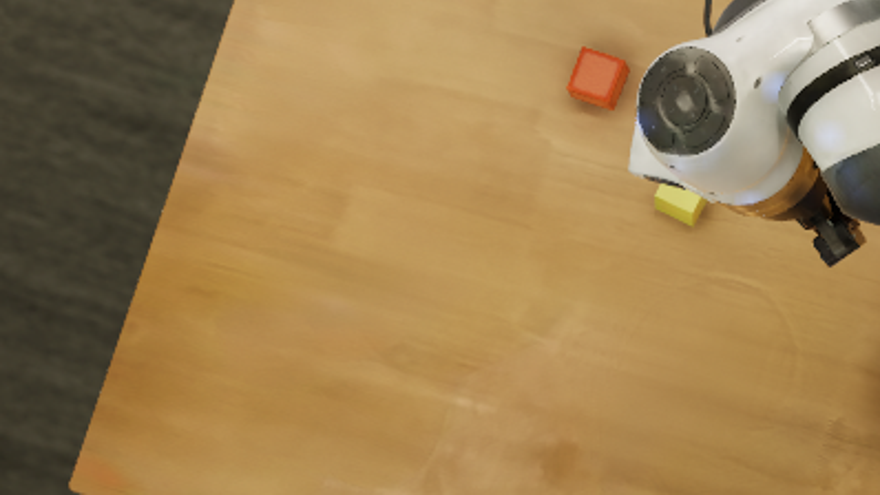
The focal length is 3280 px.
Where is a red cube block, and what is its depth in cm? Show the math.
Location: (589, 85)
Opposite edges: (572, 69), (623, 88)
Apparent size = sqrt((623 - 572)^2 + (88 - 69)^2) = 54 px
Physical size ≈ 4.4 cm
Distance from the camera = focal length * physical size / apparent size = 3280 * 4.4 / 54 = 267.3 cm
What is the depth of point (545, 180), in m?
2.62
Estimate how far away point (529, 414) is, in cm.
257.5
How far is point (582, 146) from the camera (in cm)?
261.8
